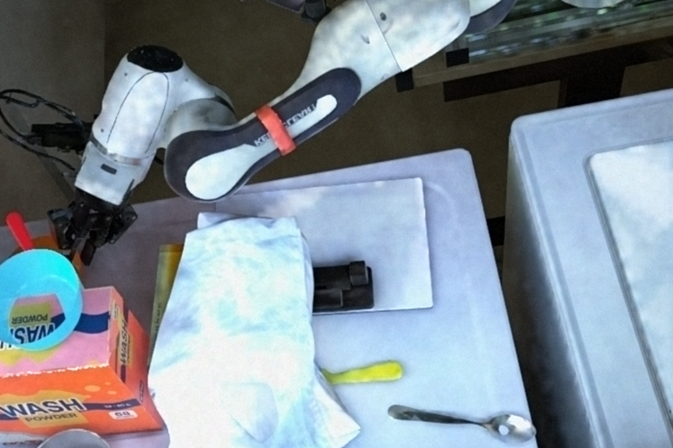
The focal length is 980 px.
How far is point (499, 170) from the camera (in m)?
2.399
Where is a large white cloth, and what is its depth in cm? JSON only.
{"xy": [217, 408], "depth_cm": 116.7}
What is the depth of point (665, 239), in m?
1.246
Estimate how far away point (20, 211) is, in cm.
208.7
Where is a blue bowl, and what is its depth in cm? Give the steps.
Pixel: (17, 279)
Opposite edges: (31, 250), (31, 350)
Size in pixels = 350 - 250 = 100 px
True size ≈ 11.9 cm
Distance from the camera = focal length × true size / size in pixels = 980 × 11.9 / 100 = 116.6 cm
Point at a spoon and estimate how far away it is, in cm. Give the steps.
Pixel: (525, 431)
Opposite edges: (391, 405), (535, 434)
Size in pixels = √((535 - 391)² + (434 - 405)²) = 147 px
True size ≈ 17.3 cm
Distance from the camera = focal length × true size / size in pixels = 980 × 17.3 / 147 = 115.3 cm
